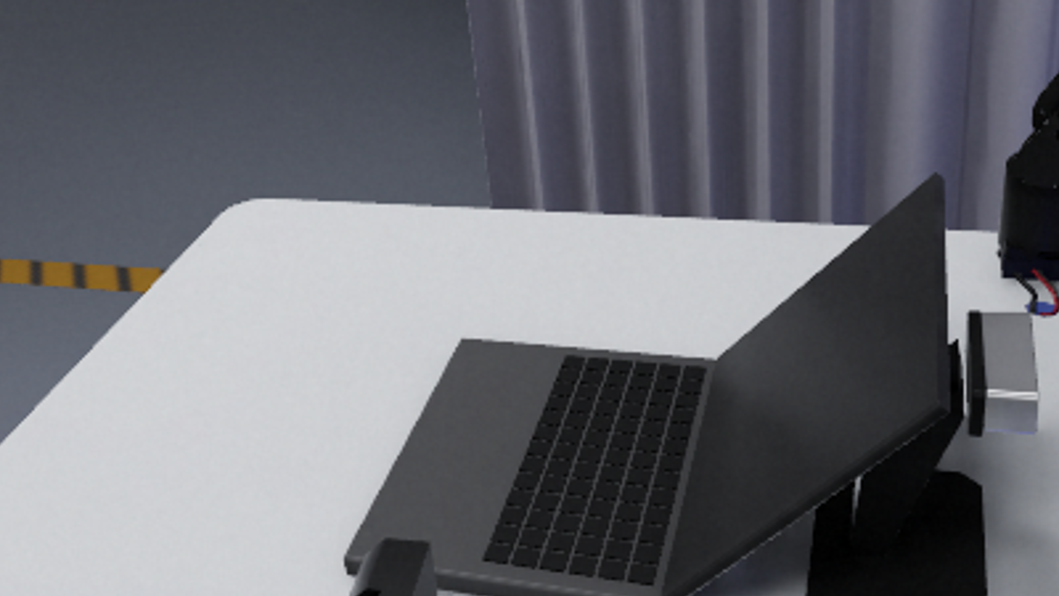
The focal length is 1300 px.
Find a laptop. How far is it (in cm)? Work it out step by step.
Location: (657, 512)
Endpoints: (344, 560), (947, 348)
Span in pixels = √((947 - 344)² + (560 - 348)²) = 639 px
Actual span ≈ 31.9 cm
Depth = focal length · actual span / span in pixels = 1300 · 31.9 / 639 = 64.9 cm
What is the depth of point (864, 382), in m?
0.60
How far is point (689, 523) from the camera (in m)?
0.67
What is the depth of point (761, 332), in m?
0.77
